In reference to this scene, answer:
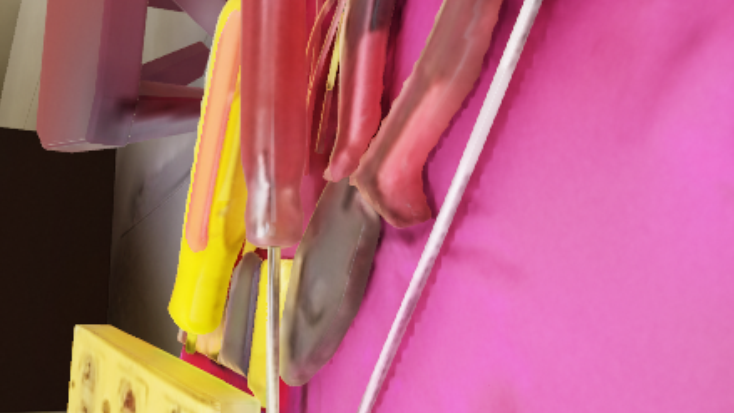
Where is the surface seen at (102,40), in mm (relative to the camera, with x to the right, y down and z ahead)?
(-258, -161, 828)

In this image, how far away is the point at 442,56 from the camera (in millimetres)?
202

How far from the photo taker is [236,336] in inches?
10.87

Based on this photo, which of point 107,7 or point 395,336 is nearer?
point 395,336

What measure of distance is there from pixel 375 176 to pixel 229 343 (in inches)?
3.66

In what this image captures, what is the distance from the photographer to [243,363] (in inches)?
10.72

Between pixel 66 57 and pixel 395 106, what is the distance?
2.649 ft

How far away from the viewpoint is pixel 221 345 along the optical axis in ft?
0.94

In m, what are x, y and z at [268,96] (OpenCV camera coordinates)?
(-0.026, -0.029, 0.231)

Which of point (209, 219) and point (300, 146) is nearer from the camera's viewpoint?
point (300, 146)

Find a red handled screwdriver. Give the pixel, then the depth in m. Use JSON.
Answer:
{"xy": [276, 131], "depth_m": 0.229}

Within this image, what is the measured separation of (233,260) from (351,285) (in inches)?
2.69

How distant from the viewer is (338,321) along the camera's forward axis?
230 mm

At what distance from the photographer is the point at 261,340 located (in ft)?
0.87

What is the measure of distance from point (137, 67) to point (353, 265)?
26.68 inches

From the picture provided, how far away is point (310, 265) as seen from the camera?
24.1 cm

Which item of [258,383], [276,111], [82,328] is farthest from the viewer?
[82,328]

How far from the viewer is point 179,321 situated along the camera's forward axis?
292mm
